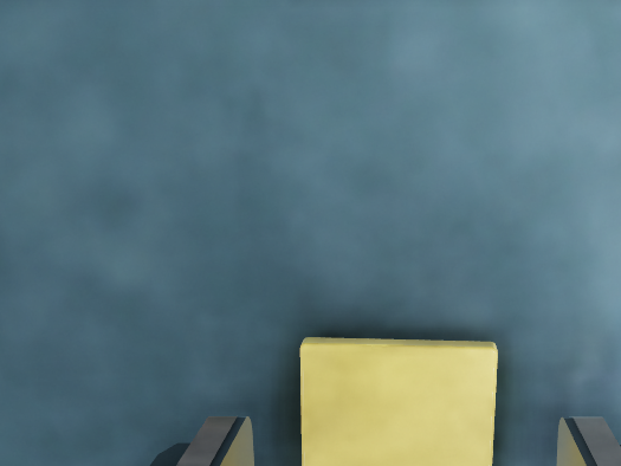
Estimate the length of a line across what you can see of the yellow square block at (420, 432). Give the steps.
Physical span: about 3.5 cm
Edges: (301, 429), (492, 434)
Apparent span = sqrt((492 - 301)^2 + (434 - 429)^2) = 191 px
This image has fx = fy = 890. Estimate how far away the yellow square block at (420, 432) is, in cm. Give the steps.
Depth = focal length * physical span / apparent span = 890 * 3.5 / 191 = 16.3 cm
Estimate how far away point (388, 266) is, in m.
0.160
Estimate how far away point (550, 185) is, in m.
0.154
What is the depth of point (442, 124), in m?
0.152
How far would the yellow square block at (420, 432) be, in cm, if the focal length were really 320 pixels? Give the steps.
Depth = focal length * physical span / apparent span = 320 * 3.5 / 191 = 5.9 cm
